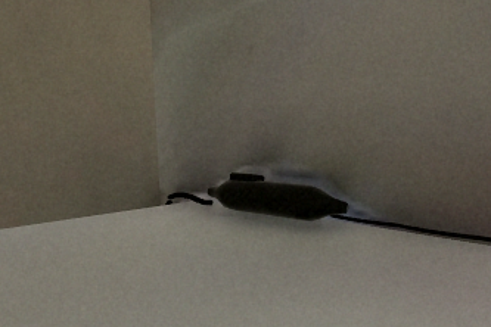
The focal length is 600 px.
How wide is the black inline cord switch at pixel (304, 208), for grasping purposes?
0.016 metres
If I'm looking through this camera, how far away is the black inline cord switch at pixel (304, 208)?
(A) 0.461 metres
(B) 0.791 metres
(C) 0.269 metres
(D) 0.157 metres
C
